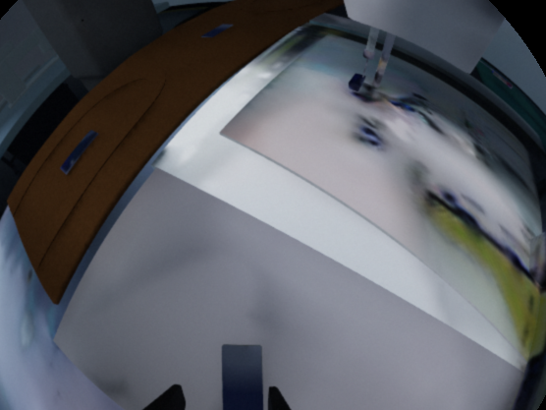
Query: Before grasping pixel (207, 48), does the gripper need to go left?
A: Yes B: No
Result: A
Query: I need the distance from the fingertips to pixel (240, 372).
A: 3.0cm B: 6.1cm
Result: A
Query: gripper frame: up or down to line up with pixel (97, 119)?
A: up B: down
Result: A
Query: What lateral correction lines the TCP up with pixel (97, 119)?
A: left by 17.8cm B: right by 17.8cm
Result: A
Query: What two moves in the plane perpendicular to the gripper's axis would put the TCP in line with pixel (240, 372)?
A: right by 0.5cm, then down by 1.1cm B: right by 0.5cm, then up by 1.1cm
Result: A
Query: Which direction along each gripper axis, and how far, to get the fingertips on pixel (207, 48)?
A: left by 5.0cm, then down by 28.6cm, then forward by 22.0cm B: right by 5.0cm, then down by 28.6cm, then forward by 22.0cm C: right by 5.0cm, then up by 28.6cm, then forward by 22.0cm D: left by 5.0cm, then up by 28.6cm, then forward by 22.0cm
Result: D
